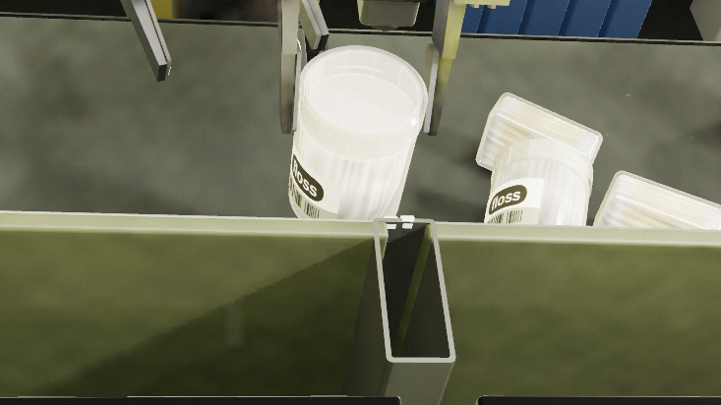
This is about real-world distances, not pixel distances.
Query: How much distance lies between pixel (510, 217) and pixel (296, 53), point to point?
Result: roughly 7.2 inches
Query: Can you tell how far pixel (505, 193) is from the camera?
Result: roughly 24.4 inches
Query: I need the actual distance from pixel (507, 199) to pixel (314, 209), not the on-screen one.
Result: roughly 5.4 inches
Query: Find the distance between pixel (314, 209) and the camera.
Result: roughly 20.9 inches
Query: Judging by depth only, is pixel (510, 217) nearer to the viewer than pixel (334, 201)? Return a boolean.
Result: false
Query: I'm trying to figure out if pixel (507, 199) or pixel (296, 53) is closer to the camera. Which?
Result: pixel (296, 53)
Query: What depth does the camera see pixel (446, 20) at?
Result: roughly 19.0 inches
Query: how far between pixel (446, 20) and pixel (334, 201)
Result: roughly 4.2 inches
